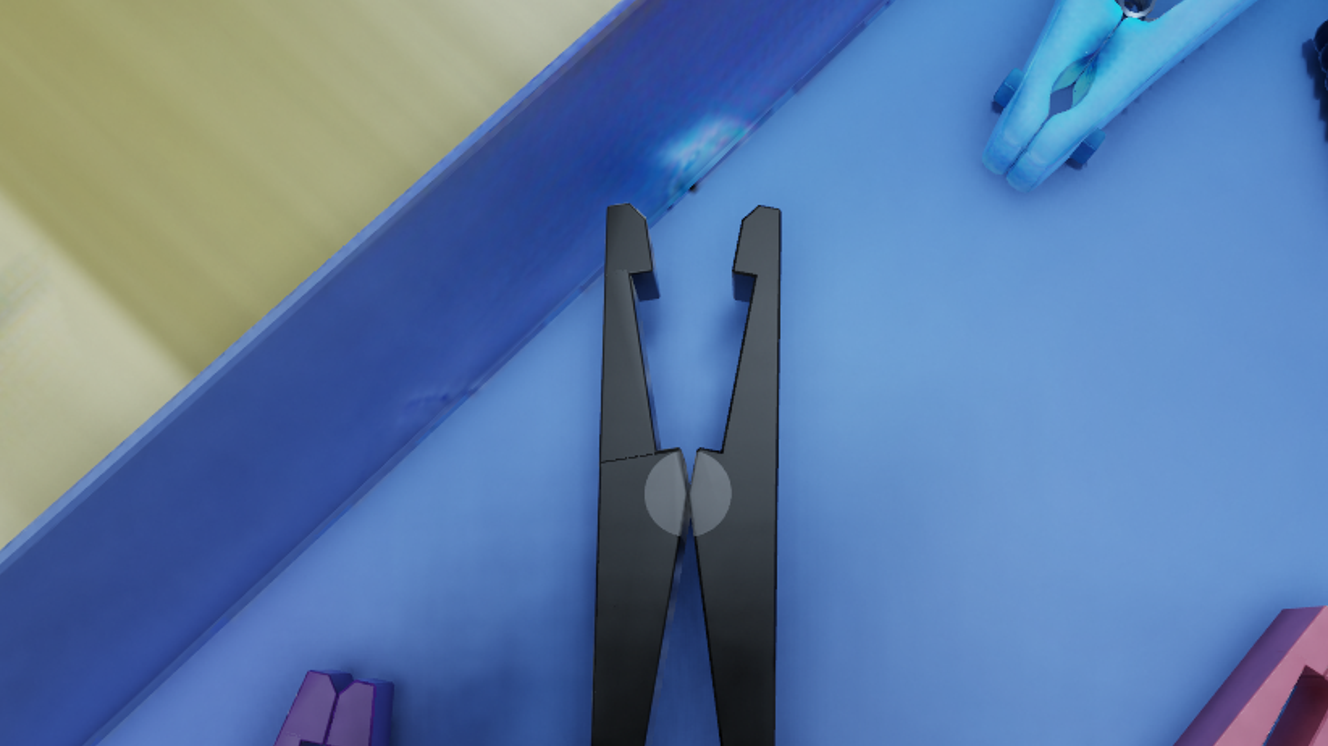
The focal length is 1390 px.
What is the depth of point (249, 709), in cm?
17.0
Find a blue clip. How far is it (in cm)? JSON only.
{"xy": [1049, 67], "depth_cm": 18.3}
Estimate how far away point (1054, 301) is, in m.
0.189
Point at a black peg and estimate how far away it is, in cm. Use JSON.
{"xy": [638, 641], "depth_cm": 14.2}
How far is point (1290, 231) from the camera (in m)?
0.193
